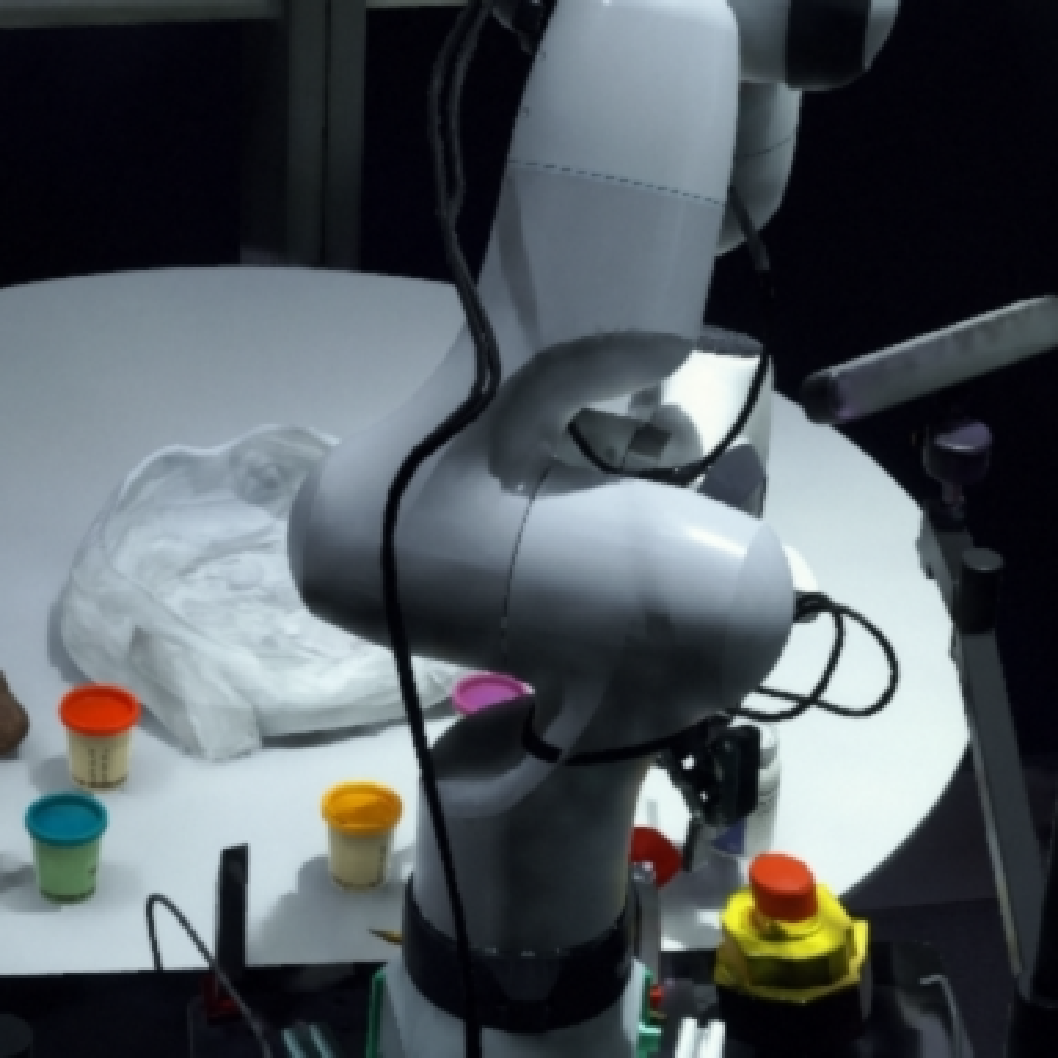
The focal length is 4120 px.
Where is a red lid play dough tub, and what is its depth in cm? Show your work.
Location: (106, 753)
Edges: (69, 761), (129, 758)
Size in pixels = √((129 − 69)² + (761 − 758)²) = 60 px
Actual size ≈ 3.8 cm
Distance from the camera = focal length × actual size / size in pixels = 4120 × 3.8 / 60 = 260.9 cm
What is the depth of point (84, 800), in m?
2.56
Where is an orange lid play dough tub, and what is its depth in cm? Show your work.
Location: (373, 861)
Edges: (327, 857), (391, 860)
Size in pixels = √((391 − 327)² + (860 − 857)²) = 64 px
Actual size ≈ 4.0 cm
Distance from the camera = focal length × actual size / size in pixels = 4120 × 4.0 / 64 = 257.5 cm
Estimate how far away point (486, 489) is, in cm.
199.4
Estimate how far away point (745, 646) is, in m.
1.98
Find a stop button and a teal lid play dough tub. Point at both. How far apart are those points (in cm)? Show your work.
Stop button: at (775, 1004), depth ≈ 230.4 cm
Teal lid play dough tub: at (75, 863), depth ≈ 253.6 cm
Gap in the image plane ≈ 43.1 cm
Depth gap = 253.6 − 230.4 = 23.2 cm
Distance = √(gap in the image plane² + depth gap²) = √(43.1² + 23.2²) = 48.9 cm
